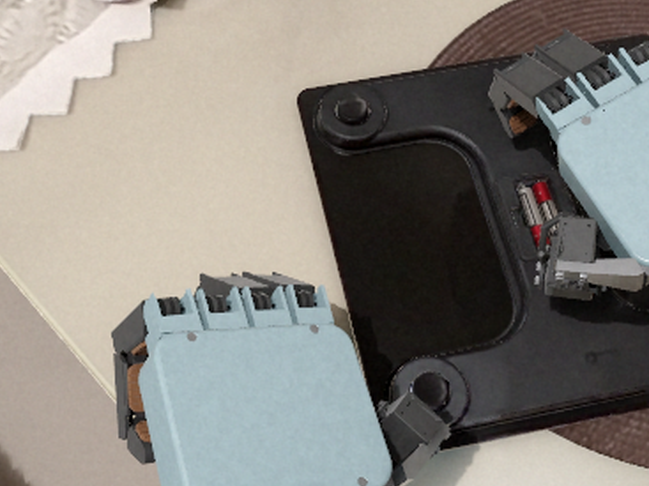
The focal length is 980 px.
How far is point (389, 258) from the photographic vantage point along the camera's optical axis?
640mm

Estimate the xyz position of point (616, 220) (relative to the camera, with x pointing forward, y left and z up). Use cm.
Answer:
(48.6, -14.4, 1.1)

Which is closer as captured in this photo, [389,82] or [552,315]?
[552,315]

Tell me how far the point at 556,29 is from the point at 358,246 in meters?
0.24

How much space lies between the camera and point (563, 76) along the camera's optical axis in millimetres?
547

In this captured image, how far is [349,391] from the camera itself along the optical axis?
1.594 ft

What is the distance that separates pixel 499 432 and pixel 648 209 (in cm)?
17.6

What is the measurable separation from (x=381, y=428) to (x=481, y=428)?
0.12 metres

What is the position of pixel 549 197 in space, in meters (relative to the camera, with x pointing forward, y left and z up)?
(0.651, -0.149, 0.030)

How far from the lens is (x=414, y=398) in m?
0.49

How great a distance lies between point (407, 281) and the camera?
2.076 feet

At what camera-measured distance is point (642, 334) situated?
0.61m

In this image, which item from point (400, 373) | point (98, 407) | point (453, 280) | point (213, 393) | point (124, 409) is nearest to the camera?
point (213, 393)

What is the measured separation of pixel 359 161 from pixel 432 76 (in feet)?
0.27

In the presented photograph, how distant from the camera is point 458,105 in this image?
26.90 inches

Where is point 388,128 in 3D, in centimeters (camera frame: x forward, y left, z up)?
(67.3, -4.4, 7.9)

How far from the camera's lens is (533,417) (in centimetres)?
59.4

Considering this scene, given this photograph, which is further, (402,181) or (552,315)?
(402,181)

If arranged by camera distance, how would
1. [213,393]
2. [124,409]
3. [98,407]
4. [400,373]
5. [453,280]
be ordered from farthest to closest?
[98,407] > [453,280] > [400,373] > [124,409] > [213,393]

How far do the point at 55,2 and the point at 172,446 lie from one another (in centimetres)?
42.6

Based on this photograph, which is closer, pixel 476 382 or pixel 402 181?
pixel 476 382

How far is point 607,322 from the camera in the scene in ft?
2.01

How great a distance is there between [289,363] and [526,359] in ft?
0.61
